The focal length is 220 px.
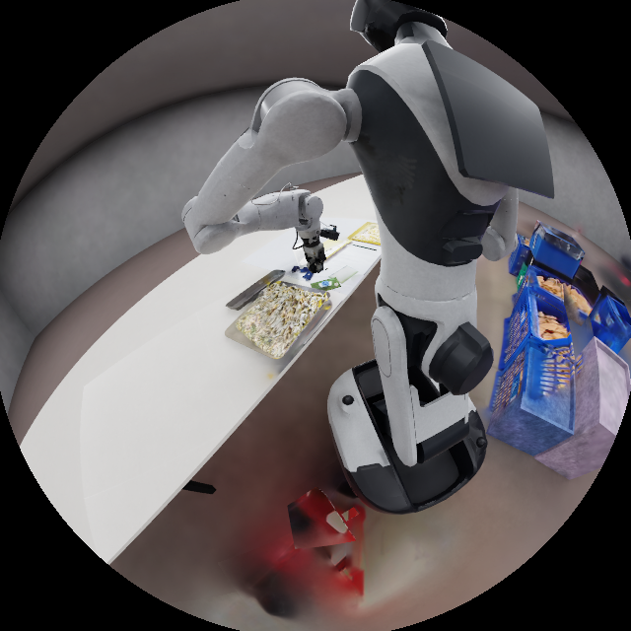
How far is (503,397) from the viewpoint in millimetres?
904

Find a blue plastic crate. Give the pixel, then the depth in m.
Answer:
[556, 333], 0.863 m

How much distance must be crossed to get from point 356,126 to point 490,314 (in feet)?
6.287

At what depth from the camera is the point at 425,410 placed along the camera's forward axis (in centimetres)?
49.4

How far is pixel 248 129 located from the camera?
0.859ft

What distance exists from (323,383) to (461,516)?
1140 millimetres

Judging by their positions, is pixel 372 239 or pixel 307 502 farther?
pixel 372 239

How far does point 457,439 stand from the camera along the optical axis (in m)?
0.514

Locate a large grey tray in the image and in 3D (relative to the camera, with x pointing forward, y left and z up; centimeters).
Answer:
[233,333], at (69.9, 27.0, -6.0)

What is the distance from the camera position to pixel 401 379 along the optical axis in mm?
482

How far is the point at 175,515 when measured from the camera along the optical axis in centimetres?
73.2

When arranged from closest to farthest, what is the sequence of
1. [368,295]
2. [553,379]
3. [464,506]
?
[464,506] < [553,379] < [368,295]

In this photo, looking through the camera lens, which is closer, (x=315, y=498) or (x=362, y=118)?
(x=362, y=118)

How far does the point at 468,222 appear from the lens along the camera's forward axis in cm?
28.2

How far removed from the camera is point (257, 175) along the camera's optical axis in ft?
0.945

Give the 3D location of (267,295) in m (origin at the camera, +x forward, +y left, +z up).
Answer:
(0.783, 0.171, 0.072)

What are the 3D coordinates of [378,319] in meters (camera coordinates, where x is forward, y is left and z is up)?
(0.502, -0.144, -0.010)

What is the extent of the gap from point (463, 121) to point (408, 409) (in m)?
0.564

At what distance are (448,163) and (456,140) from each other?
0.264ft
